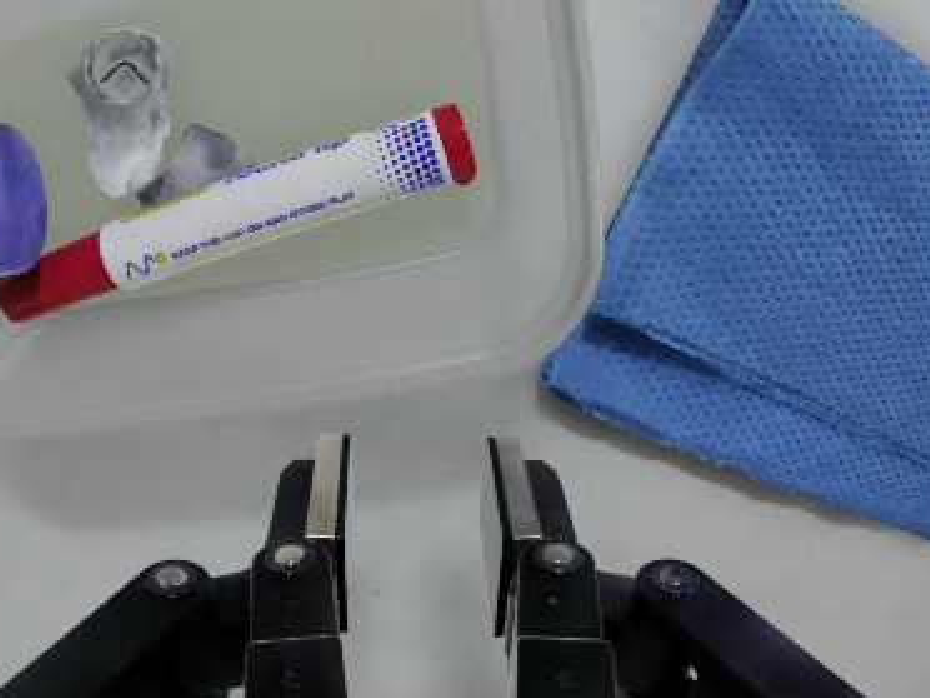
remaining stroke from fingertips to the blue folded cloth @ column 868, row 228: 0.065 meters
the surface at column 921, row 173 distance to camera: 0.199 meters
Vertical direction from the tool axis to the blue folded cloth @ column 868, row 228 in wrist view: up
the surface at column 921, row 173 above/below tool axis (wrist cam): up 0.057 meters
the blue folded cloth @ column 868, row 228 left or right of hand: right
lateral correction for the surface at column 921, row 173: right
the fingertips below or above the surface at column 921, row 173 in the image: below
